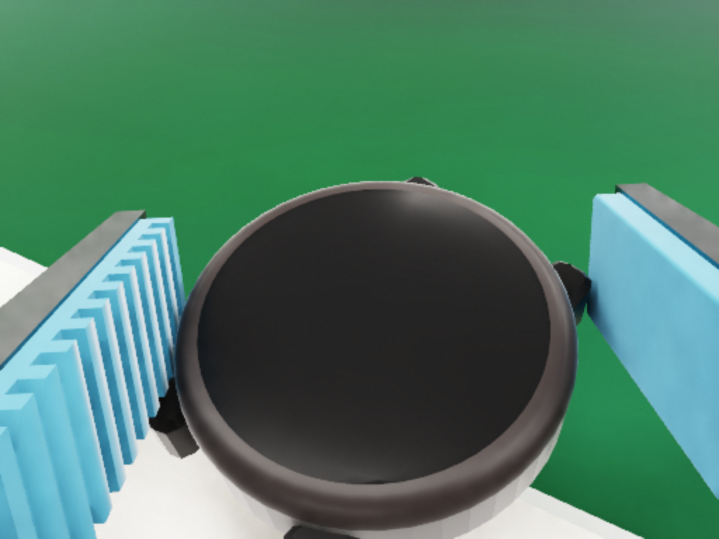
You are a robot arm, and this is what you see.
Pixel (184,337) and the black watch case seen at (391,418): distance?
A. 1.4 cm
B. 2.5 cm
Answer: B
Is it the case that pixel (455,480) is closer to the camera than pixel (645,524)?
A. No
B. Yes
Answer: B
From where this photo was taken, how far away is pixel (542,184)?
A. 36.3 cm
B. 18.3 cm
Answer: B
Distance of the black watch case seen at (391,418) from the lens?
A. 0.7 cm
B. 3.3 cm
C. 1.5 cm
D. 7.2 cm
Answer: D
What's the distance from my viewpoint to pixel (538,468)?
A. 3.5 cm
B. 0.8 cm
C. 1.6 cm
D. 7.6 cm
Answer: D
